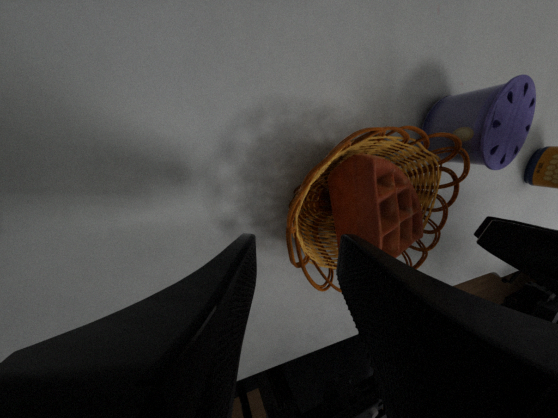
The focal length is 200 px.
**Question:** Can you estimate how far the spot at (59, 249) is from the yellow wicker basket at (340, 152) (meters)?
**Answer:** Estimated: 0.174m.

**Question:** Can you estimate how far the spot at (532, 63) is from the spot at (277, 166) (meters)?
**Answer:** Estimated: 0.367m.

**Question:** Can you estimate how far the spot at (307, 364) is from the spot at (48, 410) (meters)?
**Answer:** Estimated: 0.751m.

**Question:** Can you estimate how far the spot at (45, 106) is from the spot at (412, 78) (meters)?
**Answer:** Estimated: 0.259m.

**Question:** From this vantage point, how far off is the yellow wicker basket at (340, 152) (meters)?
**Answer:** 0.126m, roughly.

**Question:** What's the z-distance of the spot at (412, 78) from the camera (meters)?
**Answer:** 0.183m.

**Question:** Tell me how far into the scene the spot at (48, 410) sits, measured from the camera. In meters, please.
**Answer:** Its depth is about 0.018m.

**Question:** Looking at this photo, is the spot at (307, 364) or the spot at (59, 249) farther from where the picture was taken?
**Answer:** Looks like the spot at (307, 364).

